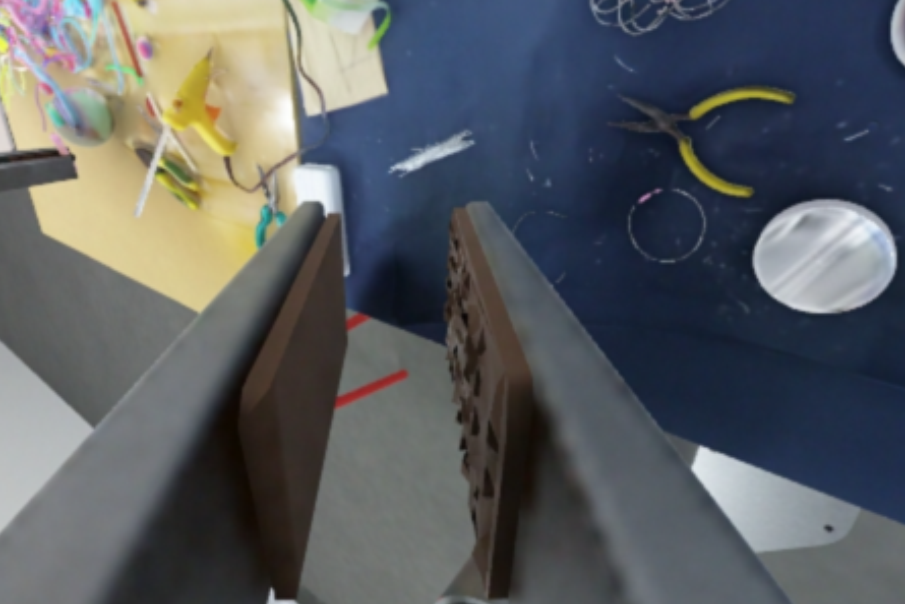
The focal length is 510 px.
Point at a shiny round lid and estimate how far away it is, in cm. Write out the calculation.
Pixel: (812, 234)
Endpoints: (824, 199), (824, 313)
Size in pixels = 313 - 199 = 114 px
Real size ≈ 8.1 cm
Distance = focal length * real size / size in pixels = 510 * 8.1 / 114 = 36.2 cm
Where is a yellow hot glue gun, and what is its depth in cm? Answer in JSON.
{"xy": [202, 121], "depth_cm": 72.8}
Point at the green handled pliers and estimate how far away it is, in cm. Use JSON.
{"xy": [265, 218], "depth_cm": 76.5}
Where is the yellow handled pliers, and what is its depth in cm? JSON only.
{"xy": [686, 149], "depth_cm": 40.1}
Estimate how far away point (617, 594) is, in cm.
2.3
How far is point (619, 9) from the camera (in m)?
0.400
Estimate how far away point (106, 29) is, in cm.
89.9
